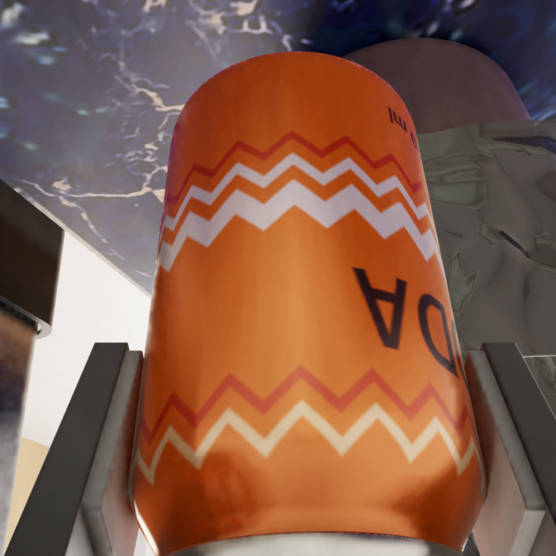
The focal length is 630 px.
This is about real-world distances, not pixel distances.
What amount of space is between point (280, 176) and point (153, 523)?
0.066m

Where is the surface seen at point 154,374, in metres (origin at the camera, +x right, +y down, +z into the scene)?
(-0.022, 0.017, 0.113)

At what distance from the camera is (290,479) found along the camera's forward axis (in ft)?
0.298

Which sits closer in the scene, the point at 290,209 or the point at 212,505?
the point at 212,505

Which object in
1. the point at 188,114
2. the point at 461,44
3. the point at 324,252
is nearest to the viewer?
the point at 324,252

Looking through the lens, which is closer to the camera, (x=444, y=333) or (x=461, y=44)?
(x=444, y=333)

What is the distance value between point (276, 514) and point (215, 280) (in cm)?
4.2

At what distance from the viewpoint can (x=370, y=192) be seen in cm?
12.3

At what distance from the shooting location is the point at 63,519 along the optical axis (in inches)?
3.63

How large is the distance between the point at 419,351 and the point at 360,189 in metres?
0.035

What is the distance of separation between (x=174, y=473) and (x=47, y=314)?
48.3 cm

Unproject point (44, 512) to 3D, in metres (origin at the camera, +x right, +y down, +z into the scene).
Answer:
(-0.034, 0.035, 0.093)

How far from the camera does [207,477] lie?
0.310 ft

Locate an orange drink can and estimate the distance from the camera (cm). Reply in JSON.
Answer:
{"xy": [242, 376], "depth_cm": 9.9}

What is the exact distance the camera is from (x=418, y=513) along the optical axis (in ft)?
0.311

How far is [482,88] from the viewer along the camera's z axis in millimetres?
332

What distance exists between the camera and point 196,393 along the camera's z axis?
101 mm

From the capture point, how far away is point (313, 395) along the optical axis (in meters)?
0.095
